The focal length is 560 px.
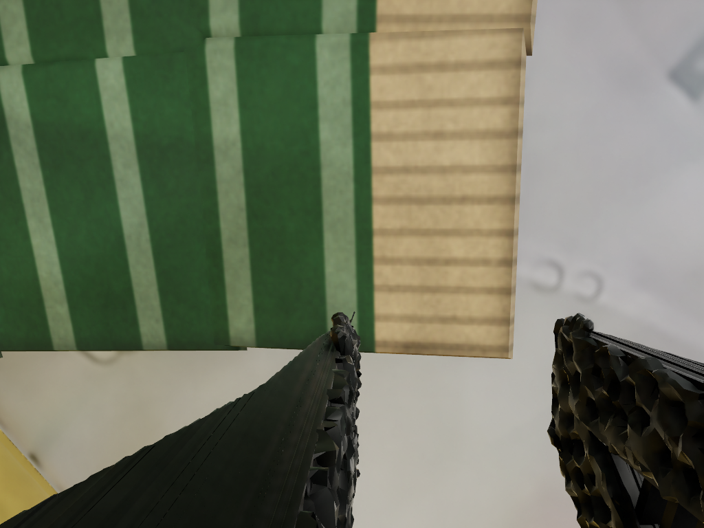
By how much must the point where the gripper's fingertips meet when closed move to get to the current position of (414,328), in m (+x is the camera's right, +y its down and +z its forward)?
(-0.001, 0.000, 0.043)

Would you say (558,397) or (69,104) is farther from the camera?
(69,104)

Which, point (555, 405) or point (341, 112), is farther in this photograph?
point (341, 112)

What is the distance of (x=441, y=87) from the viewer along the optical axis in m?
0.120

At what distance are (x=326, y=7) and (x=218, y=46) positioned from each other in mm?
26

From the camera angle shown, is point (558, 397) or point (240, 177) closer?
point (558, 397)

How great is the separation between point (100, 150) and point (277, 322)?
0.060 metres

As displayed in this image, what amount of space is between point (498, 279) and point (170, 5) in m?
0.095

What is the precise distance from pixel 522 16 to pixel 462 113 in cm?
2.2

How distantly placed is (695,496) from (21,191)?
0.151m

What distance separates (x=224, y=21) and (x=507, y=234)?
78mm

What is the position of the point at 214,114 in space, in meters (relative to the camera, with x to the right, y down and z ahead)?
(-0.031, -0.034, 0.130)

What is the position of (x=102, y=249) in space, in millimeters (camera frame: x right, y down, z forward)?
(-63, -4, 143)

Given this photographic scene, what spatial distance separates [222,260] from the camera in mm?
138

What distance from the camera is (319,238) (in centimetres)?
13.3

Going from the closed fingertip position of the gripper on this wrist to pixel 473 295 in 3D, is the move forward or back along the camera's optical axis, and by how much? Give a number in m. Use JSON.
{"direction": "forward", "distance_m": 0.038}

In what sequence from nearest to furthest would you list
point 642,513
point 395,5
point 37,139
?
point 642,513 → point 395,5 → point 37,139

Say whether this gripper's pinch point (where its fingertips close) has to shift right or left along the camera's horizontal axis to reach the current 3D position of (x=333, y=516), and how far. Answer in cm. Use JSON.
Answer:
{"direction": "left", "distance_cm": 1.7}

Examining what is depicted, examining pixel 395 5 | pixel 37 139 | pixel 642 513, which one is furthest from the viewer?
pixel 37 139

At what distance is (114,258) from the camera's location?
143mm

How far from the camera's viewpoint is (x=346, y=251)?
5.21 inches

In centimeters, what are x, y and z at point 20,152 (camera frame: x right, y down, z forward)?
(-8.2, -2.8, 14.0)

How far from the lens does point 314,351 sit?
0.069m

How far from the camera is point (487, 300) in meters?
0.129

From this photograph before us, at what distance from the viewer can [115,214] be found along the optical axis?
0.140m

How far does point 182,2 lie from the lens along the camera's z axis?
4.91 inches

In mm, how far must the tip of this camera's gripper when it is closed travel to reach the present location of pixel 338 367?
33
